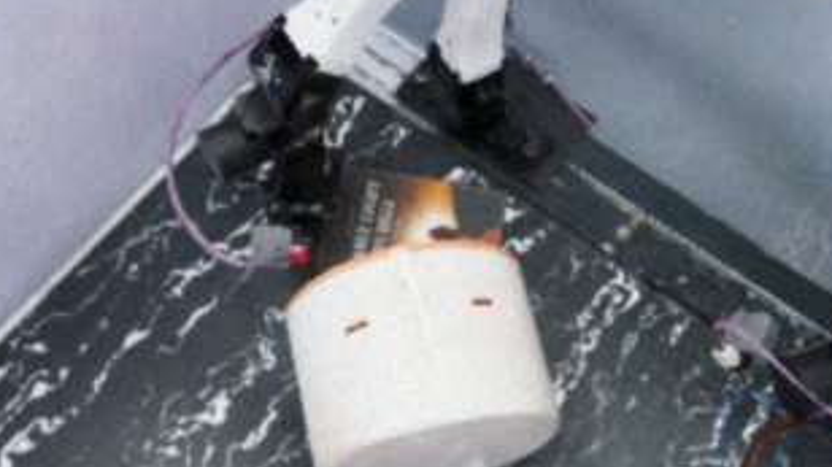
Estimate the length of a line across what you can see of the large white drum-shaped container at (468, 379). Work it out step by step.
Physical span ≈ 22.8 cm
Edges: (300, 394), (537, 335)
Apparent span = √((537 - 300)² + (394 - 335)²) = 244 px
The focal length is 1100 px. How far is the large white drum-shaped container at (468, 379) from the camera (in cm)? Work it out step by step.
Distance from the camera = focal length × physical span / apparent span = 1100 × 22.8 / 244 = 102.8 cm
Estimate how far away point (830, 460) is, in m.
1.226
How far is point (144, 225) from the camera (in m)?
1.260
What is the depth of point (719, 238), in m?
1.320
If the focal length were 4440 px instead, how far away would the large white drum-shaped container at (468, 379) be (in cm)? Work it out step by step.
Distance from the camera = focal length × physical span / apparent span = 4440 × 22.8 / 244 = 414.9 cm
